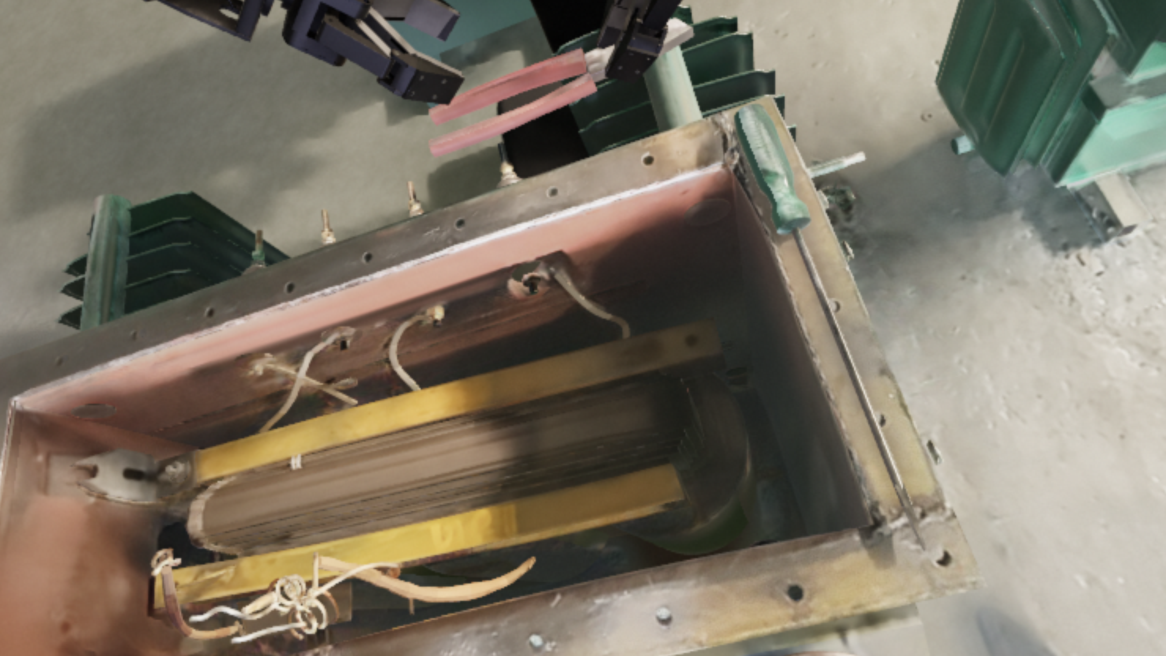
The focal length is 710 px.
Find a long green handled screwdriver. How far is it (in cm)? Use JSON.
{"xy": [788, 221], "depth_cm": 58.8}
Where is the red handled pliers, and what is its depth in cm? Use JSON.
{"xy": [490, 128], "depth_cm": 57.6}
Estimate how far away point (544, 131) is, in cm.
168.4
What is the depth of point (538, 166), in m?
1.65
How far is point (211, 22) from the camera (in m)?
0.49
